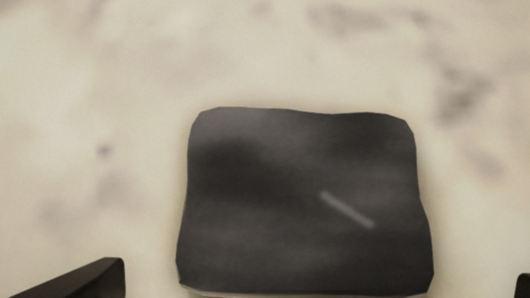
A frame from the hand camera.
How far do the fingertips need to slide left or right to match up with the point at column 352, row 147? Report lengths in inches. It's 0.5 in to the right.
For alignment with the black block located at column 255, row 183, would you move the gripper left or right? Left, no doubt.
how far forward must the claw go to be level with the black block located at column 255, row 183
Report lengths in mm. 42 mm from the fingertips.
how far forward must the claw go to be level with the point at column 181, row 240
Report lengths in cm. The point at column 181, row 240 is 3.2 cm ahead.
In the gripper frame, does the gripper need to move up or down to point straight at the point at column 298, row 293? You'd move down.
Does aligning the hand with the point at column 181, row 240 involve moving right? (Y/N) N
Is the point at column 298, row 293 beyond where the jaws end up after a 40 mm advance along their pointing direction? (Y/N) N
